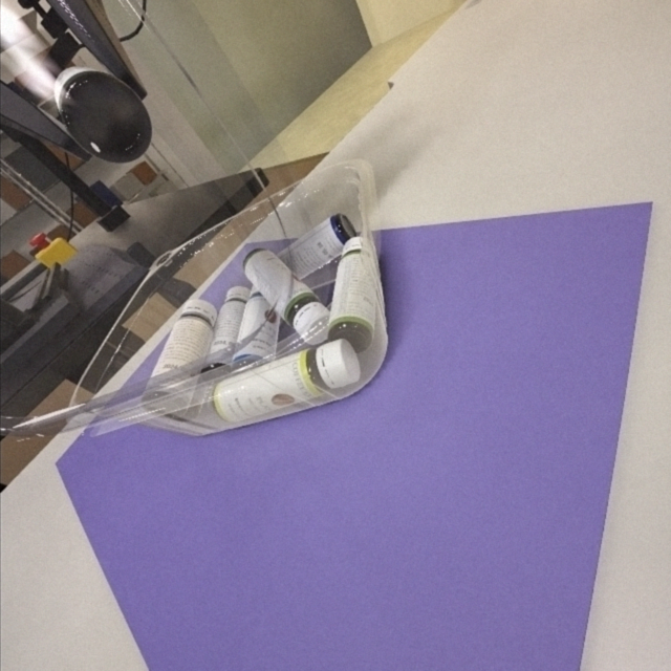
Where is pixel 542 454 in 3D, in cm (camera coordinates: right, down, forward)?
(6.8, 3.9, 11.1)

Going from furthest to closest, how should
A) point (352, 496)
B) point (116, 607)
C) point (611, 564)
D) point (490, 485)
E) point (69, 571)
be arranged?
point (69, 571), point (116, 607), point (352, 496), point (490, 485), point (611, 564)

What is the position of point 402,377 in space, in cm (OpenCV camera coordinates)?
(3.1, 2.0, 15.7)

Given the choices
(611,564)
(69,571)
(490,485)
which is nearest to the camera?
(611,564)

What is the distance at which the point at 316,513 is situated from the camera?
13.7 centimetres

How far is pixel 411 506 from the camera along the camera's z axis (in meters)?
0.121

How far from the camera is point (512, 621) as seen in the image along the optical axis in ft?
0.297

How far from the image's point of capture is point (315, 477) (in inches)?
5.78

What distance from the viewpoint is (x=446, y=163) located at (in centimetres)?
26.6

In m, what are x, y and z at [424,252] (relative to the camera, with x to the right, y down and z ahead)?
(0.054, -0.051, 0.207)

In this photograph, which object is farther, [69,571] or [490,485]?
[69,571]

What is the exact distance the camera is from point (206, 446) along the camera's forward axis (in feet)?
0.637

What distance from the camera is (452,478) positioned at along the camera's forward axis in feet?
0.393

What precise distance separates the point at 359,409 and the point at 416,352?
0.126 feet

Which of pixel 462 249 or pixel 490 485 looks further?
pixel 462 249

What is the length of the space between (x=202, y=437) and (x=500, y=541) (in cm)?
16.1

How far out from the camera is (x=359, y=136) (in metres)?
0.411

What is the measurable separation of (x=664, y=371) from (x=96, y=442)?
331 millimetres

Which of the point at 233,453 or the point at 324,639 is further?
the point at 233,453

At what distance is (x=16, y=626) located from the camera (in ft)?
0.592

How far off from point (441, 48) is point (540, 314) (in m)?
0.518

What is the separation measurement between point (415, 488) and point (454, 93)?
1.274 feet

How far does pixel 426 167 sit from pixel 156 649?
0.333 meters
